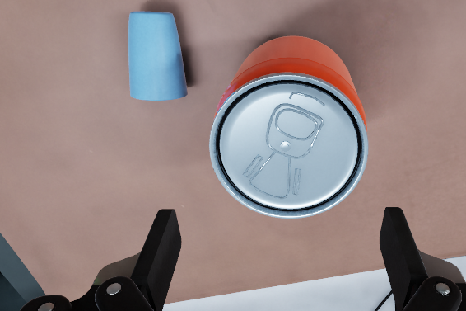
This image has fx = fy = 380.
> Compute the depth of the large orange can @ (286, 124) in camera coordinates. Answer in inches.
approximately 15.4in
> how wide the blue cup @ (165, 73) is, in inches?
approximately 2.7in
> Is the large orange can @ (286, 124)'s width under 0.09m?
no
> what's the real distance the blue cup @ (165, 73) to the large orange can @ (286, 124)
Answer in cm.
approximately 21.8cm
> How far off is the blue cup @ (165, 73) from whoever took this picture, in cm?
approximately 50.8cm
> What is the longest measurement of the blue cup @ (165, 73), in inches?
approximately 4.4in
